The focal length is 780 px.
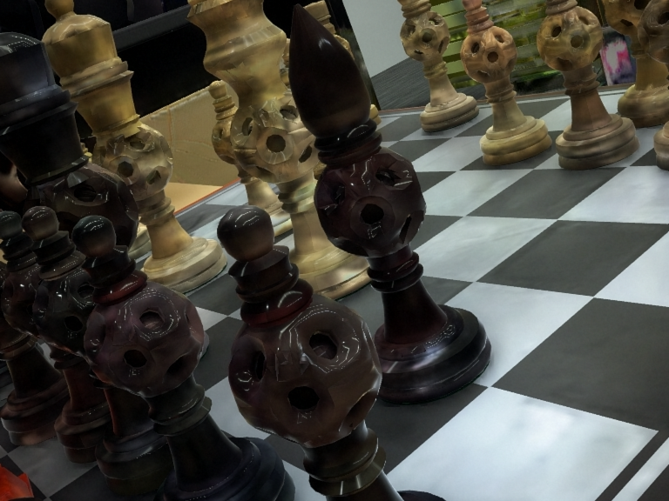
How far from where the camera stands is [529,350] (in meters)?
0.178

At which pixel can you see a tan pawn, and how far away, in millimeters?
(501, 142), 306 millimeters

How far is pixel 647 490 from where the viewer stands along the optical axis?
12.6 cm

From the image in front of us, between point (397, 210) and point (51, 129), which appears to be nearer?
point (397, 210)

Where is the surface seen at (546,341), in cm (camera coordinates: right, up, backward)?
(4.9, -2.1, -17.9)

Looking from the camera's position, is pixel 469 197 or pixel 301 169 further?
pixel 469 197

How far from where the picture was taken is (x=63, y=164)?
217 mm

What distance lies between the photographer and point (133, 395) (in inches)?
7.16

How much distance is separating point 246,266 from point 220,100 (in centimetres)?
22.7

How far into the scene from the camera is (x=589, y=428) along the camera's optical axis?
146 mm

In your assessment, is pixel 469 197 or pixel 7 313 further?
pixel 469 197

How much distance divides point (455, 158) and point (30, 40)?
7.49 inches

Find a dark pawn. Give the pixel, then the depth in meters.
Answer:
(280,349), 0.102 meters

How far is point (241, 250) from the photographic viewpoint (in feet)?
0.333

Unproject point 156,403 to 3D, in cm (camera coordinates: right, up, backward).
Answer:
(-3.3, -2.9, -14.6)

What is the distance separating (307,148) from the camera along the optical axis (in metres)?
0.242

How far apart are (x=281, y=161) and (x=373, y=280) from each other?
2.71 inches

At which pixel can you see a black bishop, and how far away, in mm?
[374,217], 166 mm

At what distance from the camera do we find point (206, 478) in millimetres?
150
